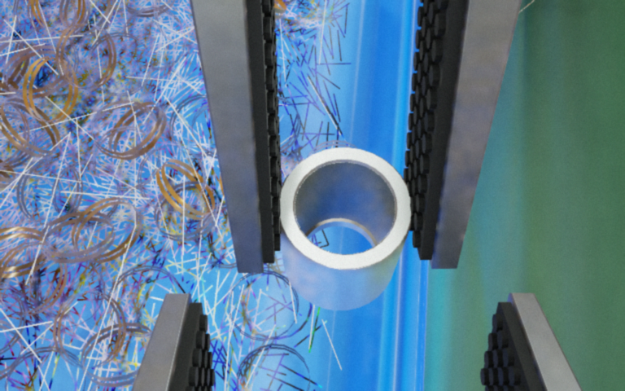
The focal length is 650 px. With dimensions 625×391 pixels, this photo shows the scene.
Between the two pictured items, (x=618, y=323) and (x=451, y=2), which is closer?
(x=451, y=2)

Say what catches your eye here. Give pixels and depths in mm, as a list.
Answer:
- silver cylinder (318, 194): 133 mm

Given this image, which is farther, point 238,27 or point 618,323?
point 618,323

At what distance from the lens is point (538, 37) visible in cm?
31.0

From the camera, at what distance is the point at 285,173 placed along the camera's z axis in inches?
10.24

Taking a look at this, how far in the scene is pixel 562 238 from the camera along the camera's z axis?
0.876 feet

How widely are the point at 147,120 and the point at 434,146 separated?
19.3 cm

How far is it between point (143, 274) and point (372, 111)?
0.111m

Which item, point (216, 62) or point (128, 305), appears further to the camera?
point (128, 305)

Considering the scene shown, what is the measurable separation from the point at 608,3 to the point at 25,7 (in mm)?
278

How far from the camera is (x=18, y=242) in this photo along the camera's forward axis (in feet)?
0.815

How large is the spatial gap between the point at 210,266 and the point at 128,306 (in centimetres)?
3.3

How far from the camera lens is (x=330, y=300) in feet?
0.433

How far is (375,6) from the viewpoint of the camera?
29.6cm

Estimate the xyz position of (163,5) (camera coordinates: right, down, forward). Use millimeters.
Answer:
(-65, -84, 285)

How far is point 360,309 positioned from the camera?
0.227 m

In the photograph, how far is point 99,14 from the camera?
295 millimetres

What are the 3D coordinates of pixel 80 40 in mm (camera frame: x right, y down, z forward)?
(-103, -69, 288)
